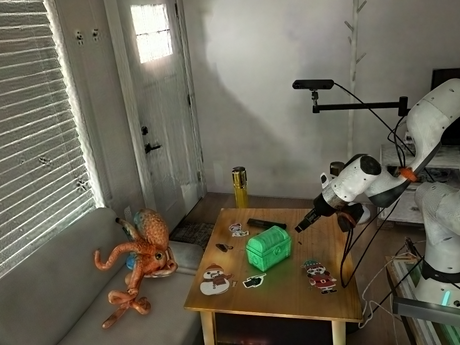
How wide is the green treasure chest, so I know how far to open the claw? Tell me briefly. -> Close to 0.16 m.
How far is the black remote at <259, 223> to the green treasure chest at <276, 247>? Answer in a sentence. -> They're about 0.25 m apart.
